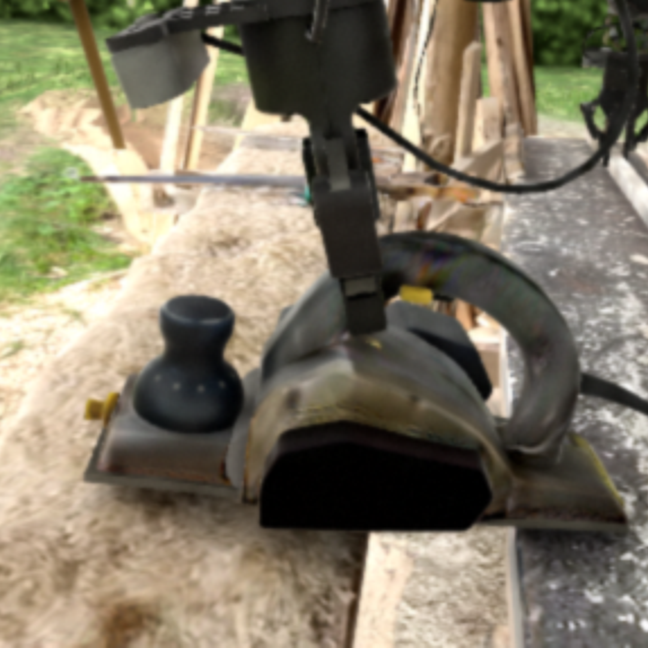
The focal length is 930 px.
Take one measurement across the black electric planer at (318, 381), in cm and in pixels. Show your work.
True span ≈ 28.2 cm
Edge pixels: (126, 381), (607, 381)
Span in pixels = 607 - 126 = 481 px
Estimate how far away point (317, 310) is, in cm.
51.4
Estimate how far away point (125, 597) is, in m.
0.462
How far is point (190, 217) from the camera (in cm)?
108.3
